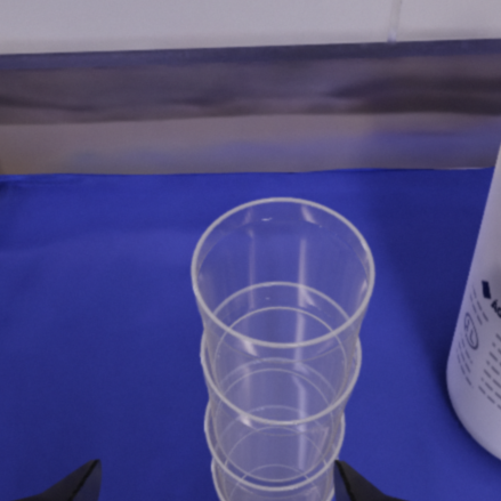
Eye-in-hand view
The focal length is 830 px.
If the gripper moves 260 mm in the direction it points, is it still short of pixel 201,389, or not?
no
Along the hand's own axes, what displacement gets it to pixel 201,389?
1.5 cm to the left / 5.5 cm down / 19.2 cm forward
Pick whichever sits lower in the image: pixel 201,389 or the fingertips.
the fingertips
